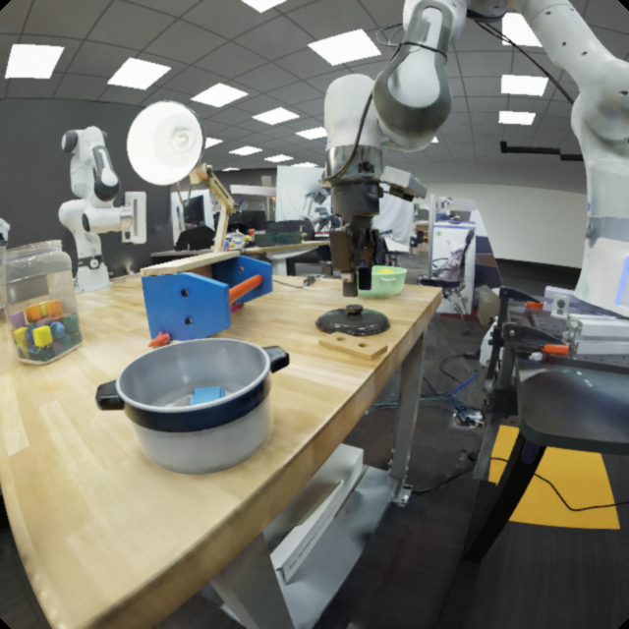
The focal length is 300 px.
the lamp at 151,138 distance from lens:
449 millimetres.
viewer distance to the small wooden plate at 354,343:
392 millimetres.
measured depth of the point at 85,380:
302 millimetres.
